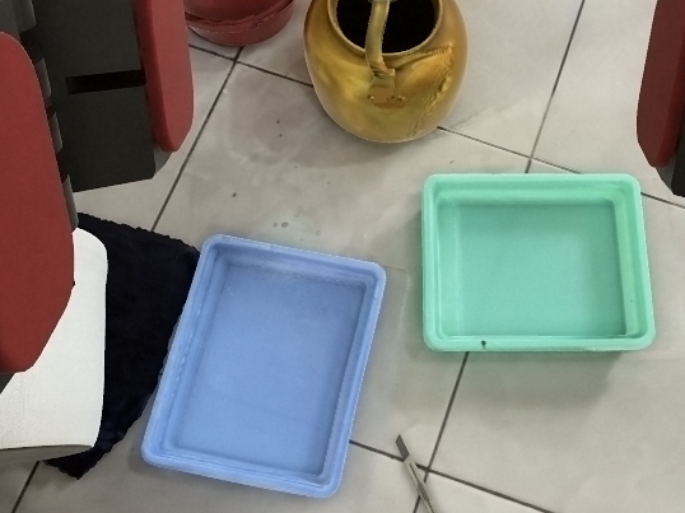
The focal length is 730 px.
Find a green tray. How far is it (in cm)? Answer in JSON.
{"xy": [530, 236], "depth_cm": 90.5}
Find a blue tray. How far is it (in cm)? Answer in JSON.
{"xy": [285, 383], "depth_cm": 83.7}
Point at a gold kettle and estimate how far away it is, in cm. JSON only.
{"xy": [380, 38], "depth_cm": 73.1}
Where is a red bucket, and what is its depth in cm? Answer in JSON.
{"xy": [252, 1], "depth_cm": 87.4}
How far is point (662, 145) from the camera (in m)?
0.138
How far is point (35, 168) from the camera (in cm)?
8.4
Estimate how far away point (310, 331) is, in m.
0.857
